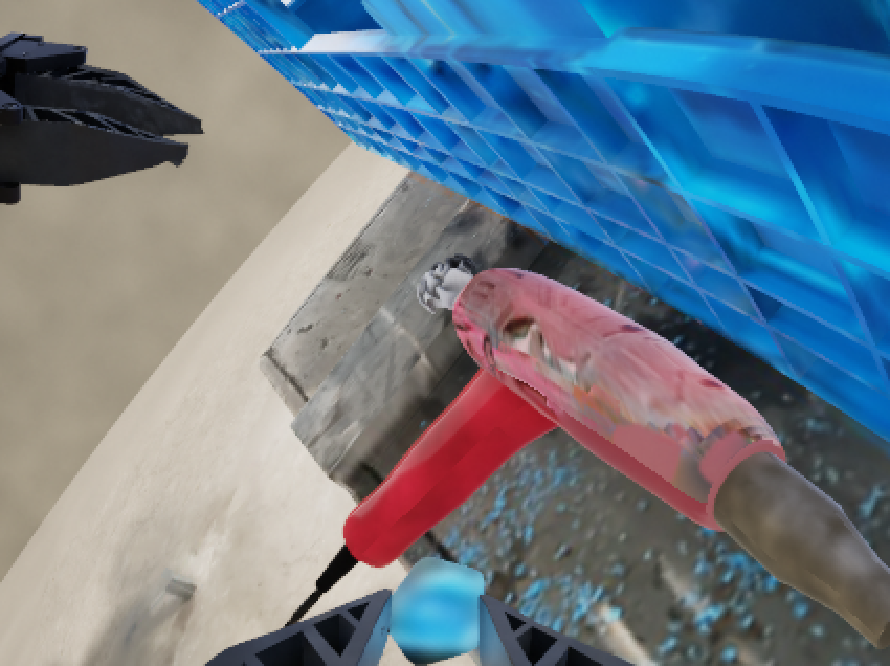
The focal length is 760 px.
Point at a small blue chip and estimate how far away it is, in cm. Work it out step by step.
Location: (430, 623)
Endpoints: (431, 663), (440, 559)
Size in the image = √((440 - 431)² + (663 - 559)²) = 104 px
Actual size ≈ 1.7 cm
Depth = focal length × actual size / size in the image = 760 × 1.7 / 104 = 12.4 cm
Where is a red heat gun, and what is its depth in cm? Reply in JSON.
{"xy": [541, 336], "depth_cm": 34.4}
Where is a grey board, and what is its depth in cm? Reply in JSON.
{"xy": [384, 380], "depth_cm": 51.9}
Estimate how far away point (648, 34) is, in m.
0.184
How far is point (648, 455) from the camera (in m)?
0.284
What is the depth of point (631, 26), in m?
0.199
